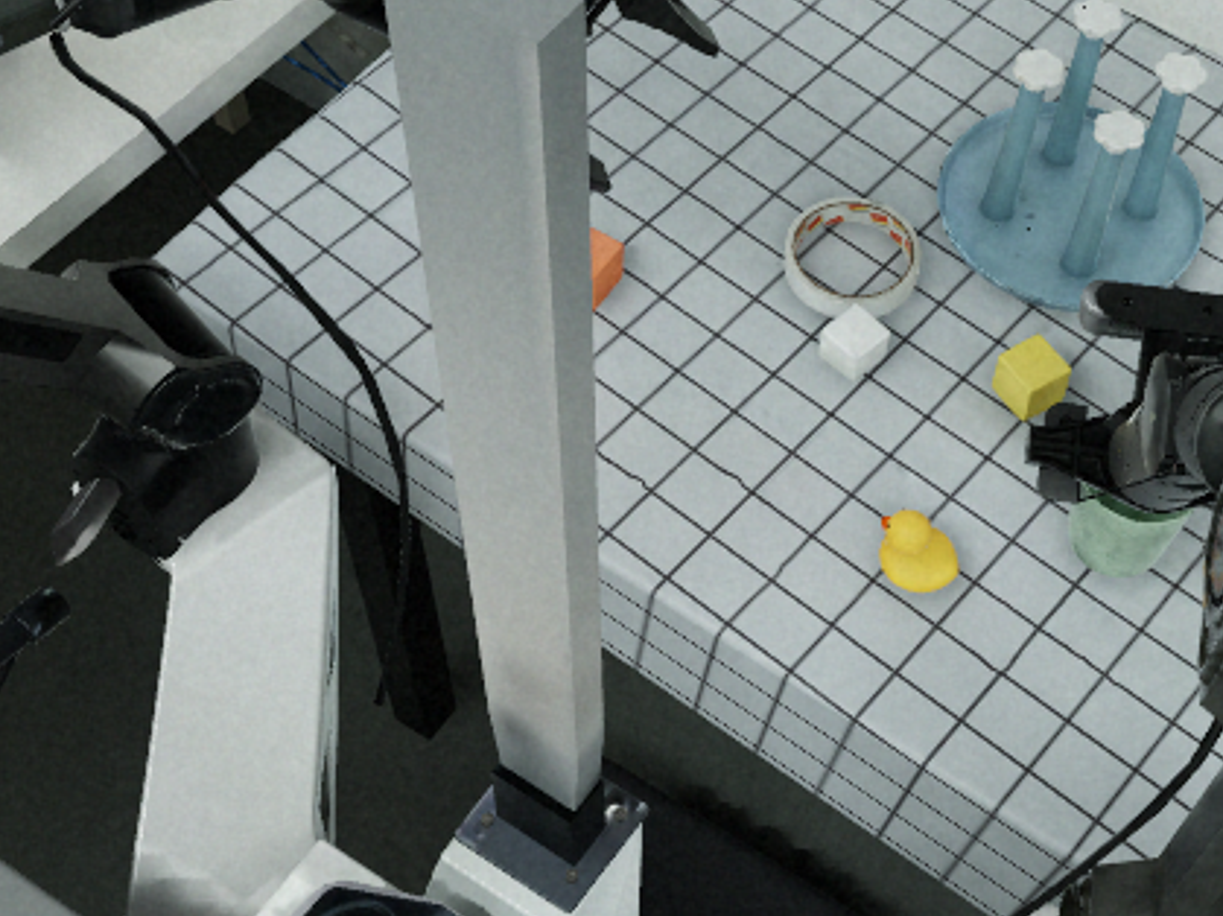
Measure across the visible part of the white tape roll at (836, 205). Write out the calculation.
Physical size ≈ 8.8 cm
Edges: (785, 258), (918, 258)
Size in the image = 918 − 785 = 133 px
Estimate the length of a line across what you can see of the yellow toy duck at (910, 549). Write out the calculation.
Physical size ≈ 5.3 cm
Edges: (881, 520), (945, 584)
Size in the image = √((945 − 881)² + (584 − 520)²) = 91 px
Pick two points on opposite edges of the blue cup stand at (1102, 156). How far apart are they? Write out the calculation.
Physical size ≈ 18.5 cm
Edges: (1011, 294), (1172, 52)
Size in the image = √((1172 − 1011)² + (294 − 52)²) = 291 px
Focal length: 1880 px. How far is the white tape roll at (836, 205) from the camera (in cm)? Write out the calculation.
Distance from the camera = focal length × physical size / size in the image = 1880 × 8.8 / 133 = 124.4 cm
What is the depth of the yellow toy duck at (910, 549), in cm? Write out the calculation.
Distance from the camera = focal length × physical size / size in the image = 1880 × 5.3 / 91 = 109.5 cm
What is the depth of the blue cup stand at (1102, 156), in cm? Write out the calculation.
Distance from the camera = focal length × physical size / size in the image = 1880 × 18.5 / 291 = 119.5 cm
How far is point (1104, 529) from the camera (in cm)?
108.0
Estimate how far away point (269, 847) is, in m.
1.04
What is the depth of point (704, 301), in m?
1.23
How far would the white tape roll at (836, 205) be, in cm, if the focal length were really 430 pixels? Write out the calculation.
Distance from the camera = focal length × physical size / size in the image = 430 × 8.8 / 133 = 28.5 cm
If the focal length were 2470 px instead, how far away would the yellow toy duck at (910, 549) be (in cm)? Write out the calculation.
Distance from the camera = focal length × physical size / size in the image = 2470 × 5.3 / 91 = 143.9 cm
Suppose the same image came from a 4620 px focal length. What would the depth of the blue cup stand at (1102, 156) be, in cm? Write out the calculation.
Distance from the camera = focal length × physical size / size in the image = 4620 × 18.5 / 291 = 293.7 cm
